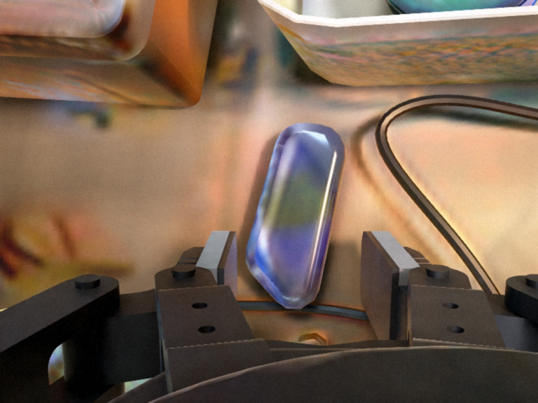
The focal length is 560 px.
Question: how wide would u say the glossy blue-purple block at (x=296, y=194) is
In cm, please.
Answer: 2.4cm.

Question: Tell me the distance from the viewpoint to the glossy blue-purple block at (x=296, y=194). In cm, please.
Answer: 17.1cm.

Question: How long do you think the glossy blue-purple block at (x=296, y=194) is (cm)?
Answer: 5.6cm.

